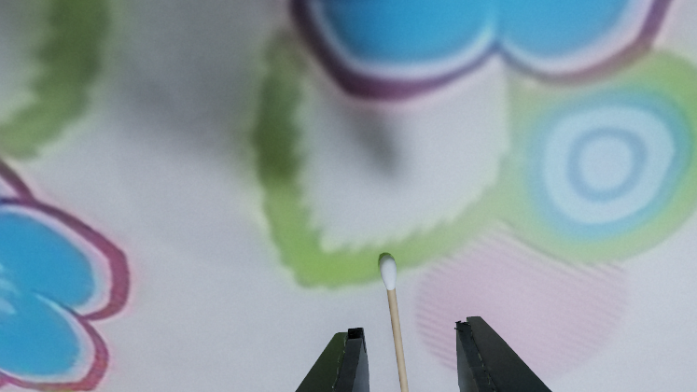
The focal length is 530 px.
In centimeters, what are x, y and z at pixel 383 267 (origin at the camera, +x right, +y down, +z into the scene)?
(0.9, 1.7, 12.6)

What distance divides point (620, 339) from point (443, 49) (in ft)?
0.317

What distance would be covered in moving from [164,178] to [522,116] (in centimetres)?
7.7

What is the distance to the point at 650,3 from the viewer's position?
93 millimetres

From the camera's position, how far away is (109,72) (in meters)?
0.106

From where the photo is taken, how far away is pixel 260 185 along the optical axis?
118 mm

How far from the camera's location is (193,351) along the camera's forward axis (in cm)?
14.7

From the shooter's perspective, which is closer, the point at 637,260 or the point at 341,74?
the point at 341,74

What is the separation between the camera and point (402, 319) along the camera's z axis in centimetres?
13.8

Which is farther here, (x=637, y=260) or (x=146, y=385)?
(x=146, y=385)

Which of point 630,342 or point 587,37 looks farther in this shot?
point 630,342

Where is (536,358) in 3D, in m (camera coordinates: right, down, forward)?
(0.053, 0.046, 0.145)

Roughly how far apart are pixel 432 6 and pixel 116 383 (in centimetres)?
13.2

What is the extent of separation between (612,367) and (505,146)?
81 mm

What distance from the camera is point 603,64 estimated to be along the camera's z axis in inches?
3.93

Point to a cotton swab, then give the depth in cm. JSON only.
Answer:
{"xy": [388, 263], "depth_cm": 12.5}

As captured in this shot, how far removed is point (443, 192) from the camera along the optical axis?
0.117 m

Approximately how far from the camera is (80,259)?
5.16 inches
